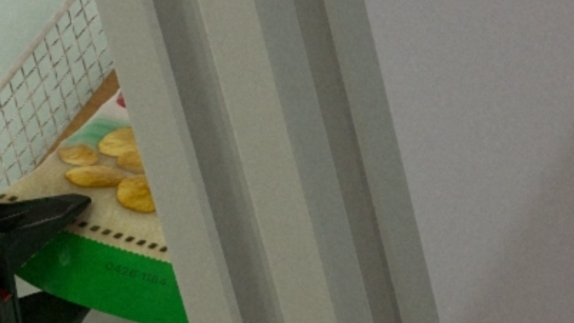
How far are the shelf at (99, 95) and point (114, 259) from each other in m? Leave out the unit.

0.24

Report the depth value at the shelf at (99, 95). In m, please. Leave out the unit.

2.26

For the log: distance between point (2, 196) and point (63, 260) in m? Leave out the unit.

0.05

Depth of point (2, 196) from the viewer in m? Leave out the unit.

2.07

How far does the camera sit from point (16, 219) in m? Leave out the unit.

2.03

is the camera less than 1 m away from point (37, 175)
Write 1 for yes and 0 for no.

0

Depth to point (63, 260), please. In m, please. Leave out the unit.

2.05

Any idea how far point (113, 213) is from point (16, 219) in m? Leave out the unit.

0.05

